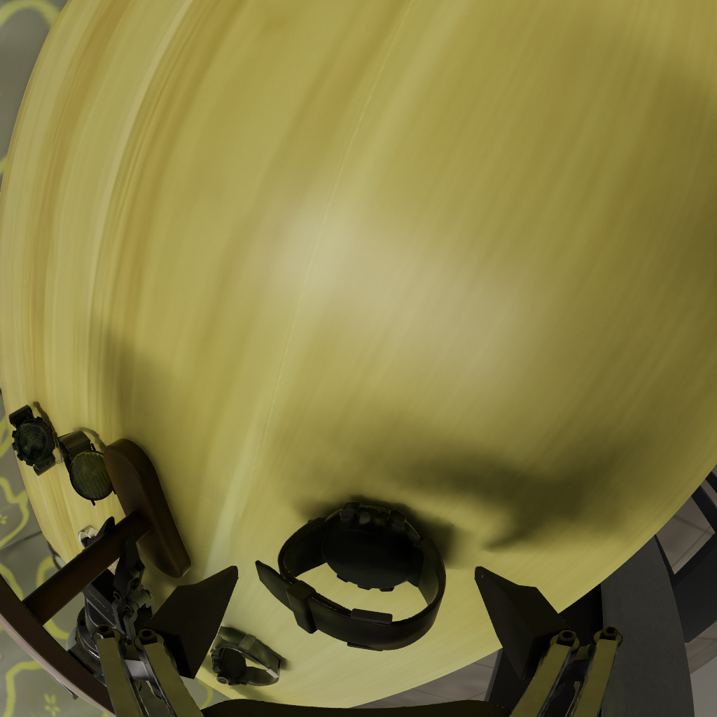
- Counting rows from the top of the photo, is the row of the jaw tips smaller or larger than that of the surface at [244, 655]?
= smaller
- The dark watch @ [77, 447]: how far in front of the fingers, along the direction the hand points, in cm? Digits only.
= 5.7
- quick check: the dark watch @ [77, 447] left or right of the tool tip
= left
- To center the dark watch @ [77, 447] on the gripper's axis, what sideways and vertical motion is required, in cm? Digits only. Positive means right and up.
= -21.1, 3.2
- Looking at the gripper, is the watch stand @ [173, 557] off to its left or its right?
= left
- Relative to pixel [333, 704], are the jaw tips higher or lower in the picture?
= higher
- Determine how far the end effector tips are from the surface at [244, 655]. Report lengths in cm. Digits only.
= 28.9
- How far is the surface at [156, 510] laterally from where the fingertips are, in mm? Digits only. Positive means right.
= -135
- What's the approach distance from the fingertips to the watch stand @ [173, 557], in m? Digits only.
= 0.068
